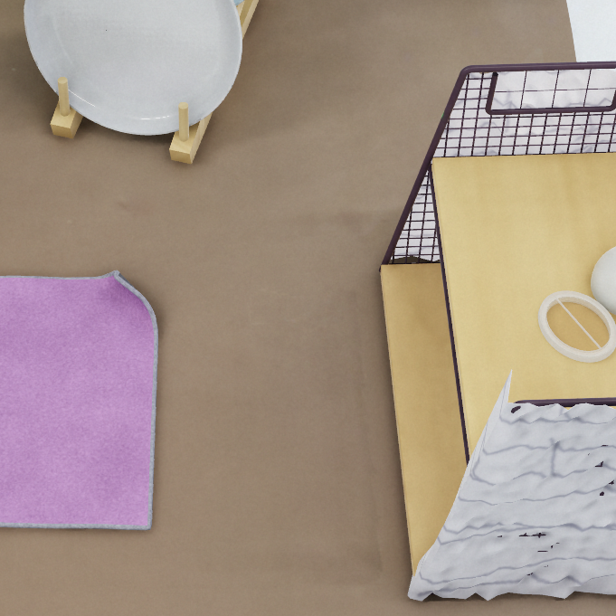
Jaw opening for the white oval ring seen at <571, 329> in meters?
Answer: Measured across, the white oval ring seen at <571, 329> comes to 0.06 m.
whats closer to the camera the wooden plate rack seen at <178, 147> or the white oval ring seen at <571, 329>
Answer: For the wooden plate rack seen at <178, 147> versus the white oval ring seen at <571, 329>, closer to the camera is the white oval ring.
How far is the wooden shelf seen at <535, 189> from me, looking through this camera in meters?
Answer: Relative to the camera, the wooden shelf seen at <535, 189> sits at a depth of 1.59 m.
